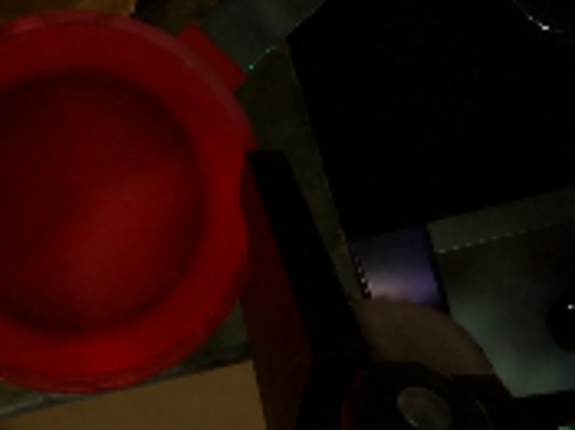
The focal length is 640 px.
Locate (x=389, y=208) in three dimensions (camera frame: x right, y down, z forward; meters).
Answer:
(0.034, -0.004, 0.265)

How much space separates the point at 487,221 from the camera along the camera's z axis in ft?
0.883

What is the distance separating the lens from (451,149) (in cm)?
26.5

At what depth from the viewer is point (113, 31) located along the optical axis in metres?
0.088

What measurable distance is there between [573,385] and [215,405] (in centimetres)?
21.9

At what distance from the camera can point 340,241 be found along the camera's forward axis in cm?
26.5

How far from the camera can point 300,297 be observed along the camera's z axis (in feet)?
0.241

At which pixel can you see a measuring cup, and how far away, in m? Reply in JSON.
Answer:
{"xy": [83, 205], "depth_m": 0.112}

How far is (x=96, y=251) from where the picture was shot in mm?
113

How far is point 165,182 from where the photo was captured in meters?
0.118

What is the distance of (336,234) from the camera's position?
265 millimetres

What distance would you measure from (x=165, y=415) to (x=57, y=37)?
1.350 feet

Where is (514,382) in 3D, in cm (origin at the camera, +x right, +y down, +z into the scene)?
(8.9, 6.8, 33.2)
